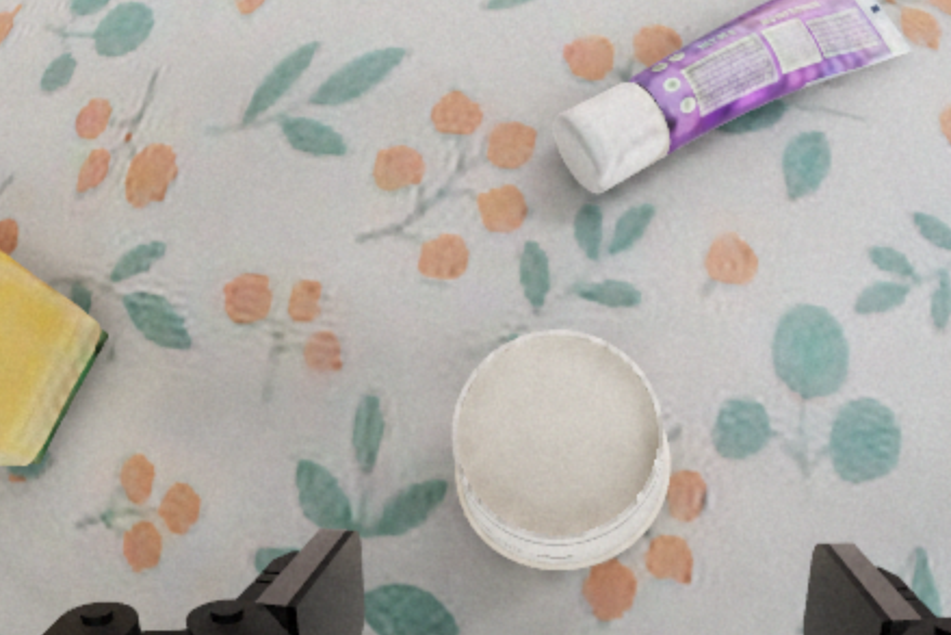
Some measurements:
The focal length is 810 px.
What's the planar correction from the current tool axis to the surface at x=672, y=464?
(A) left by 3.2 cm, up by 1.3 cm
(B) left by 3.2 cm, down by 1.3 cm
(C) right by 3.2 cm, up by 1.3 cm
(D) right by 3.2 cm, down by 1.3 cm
(D) right by 3.2 cm, down by 1.3 cm
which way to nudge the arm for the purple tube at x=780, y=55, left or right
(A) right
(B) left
(A) right
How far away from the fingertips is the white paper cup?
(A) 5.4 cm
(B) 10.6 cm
(A) 5.4 cm
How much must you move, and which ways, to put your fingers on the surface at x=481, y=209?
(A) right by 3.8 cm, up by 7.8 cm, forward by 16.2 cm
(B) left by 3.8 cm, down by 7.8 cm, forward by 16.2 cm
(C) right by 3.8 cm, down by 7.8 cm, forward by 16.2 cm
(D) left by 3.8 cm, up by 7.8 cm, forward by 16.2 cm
(D) left by 3.8 cm, up by 7.8 cm, forward by 16.2 cm
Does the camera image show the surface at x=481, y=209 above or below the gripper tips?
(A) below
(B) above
(B) above
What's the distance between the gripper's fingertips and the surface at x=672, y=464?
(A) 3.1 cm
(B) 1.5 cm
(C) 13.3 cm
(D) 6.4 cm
(C) 13.3 cm
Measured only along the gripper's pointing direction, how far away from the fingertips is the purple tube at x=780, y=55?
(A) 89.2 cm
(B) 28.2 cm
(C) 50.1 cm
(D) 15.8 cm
(D) 15.8 cm
